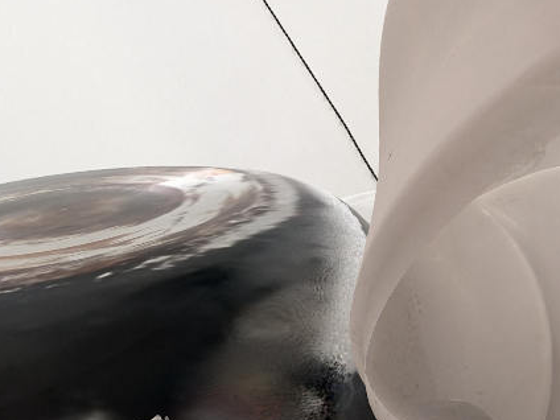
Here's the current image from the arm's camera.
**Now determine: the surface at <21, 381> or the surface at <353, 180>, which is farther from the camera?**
the surface at <353, 180>

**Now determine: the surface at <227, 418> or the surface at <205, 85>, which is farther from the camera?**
the surface at <205, 85>

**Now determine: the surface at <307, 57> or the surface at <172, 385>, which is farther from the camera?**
the surface at <307, 57>

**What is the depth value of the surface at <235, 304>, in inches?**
roughly 10.5 inches

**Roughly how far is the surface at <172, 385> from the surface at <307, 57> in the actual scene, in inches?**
roughly 22.9 inches

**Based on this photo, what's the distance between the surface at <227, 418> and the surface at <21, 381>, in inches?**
roughly 2.3 inches

